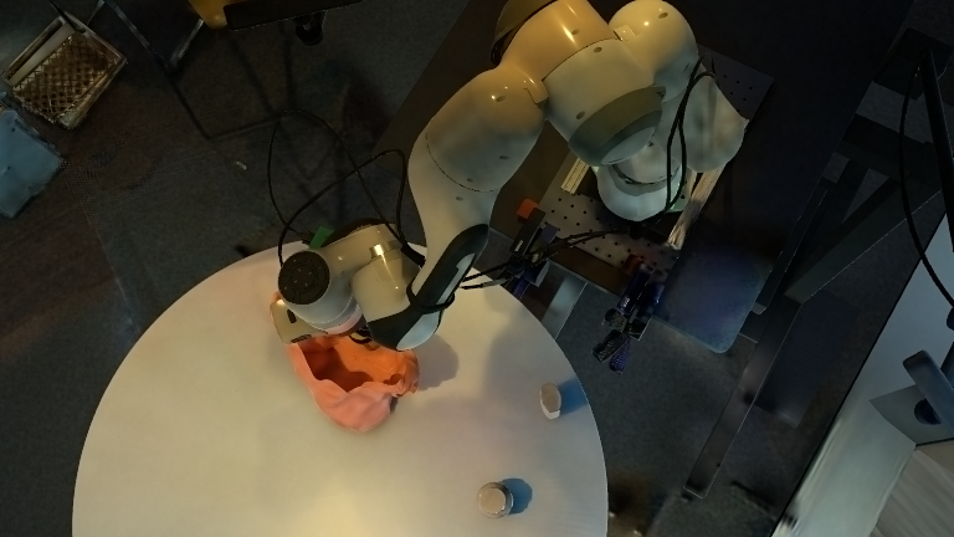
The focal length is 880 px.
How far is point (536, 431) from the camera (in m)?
1.489
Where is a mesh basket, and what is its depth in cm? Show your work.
Position in the image: (59, 71)
Endpoints: (30, 108), (96, 45)
Size in pixels = √((96 - 30)² + (108 - 45)²) = 91 px
Actual size ≈ 30.1 cm
Distance = focal length × actual size / size in pixels = 880 × 30.1 / 91 = 291.1 cm
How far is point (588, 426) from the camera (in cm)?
148.5
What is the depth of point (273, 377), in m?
1.546
